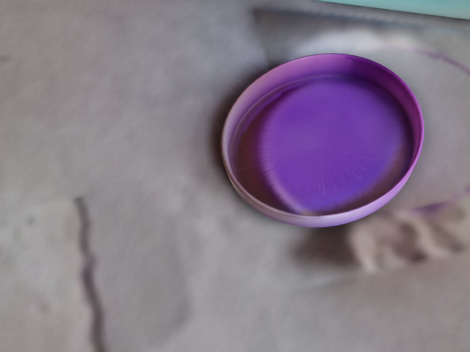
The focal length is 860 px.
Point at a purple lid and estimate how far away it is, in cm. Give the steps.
Location: (308, 159)
Edge pixels: (227, 172), (420, 108)
Span in pixels = √((420 - 227)² + (172 - 108)²) = 203 px
Actual span ≈ 9.8 cm
Distance = focal length · actual span / span in pixels = 860 · 9.8 / 203 = 41.5 cm
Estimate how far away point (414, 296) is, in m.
0.39
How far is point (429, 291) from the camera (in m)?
0.39
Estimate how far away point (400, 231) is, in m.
0.40
